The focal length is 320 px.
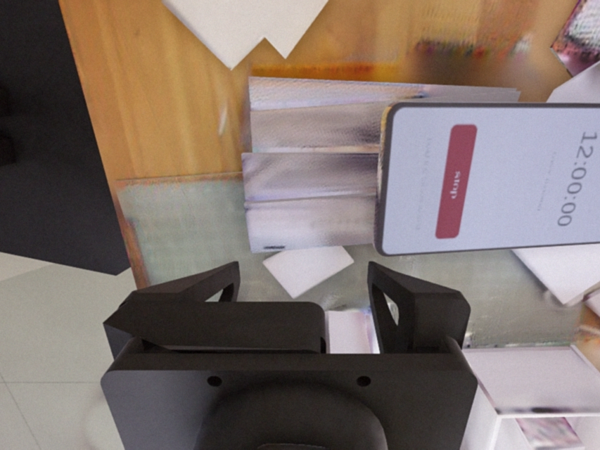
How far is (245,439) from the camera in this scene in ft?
0.244

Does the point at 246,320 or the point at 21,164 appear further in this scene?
the point at 21,164

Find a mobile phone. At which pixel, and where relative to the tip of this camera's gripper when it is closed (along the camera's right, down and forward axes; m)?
[548,154], offset (0.118, -0.062, -0.041)

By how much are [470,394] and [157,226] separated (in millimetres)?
185

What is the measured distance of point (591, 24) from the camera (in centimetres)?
14.8

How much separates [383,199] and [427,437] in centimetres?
9.4

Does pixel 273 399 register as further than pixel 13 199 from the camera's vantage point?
No

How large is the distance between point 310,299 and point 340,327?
27mm

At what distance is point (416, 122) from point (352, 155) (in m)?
0.037

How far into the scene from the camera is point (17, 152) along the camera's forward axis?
68.2 cm

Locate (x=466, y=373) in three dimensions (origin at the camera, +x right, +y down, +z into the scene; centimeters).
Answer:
(4.4, 3.9, 8.3)

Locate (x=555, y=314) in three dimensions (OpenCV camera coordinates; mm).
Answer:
(178, 62, 215)

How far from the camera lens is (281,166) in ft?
0.556

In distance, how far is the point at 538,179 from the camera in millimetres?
154

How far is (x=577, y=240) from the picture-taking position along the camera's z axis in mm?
169

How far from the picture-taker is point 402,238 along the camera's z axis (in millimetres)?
158

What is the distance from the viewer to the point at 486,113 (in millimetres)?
140

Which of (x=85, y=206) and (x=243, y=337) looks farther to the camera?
(x=85, y=206)
